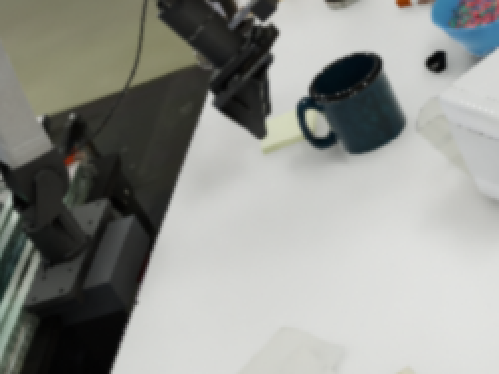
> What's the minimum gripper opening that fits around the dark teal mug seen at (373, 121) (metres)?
0.13
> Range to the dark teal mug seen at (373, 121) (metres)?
1.73
